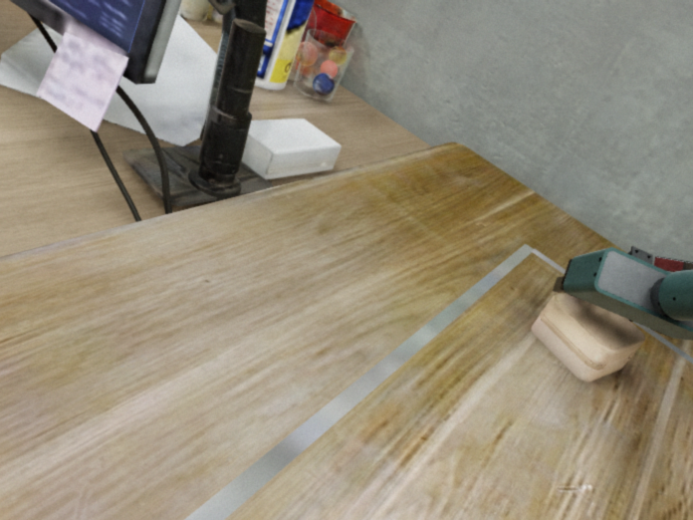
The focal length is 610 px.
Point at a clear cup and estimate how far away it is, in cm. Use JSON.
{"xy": [319, 53], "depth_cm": 106.0}
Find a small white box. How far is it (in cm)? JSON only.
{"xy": [296, 151], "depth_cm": 81.4}
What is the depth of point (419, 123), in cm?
118.1
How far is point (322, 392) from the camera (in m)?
0.498
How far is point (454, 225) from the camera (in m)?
0.849
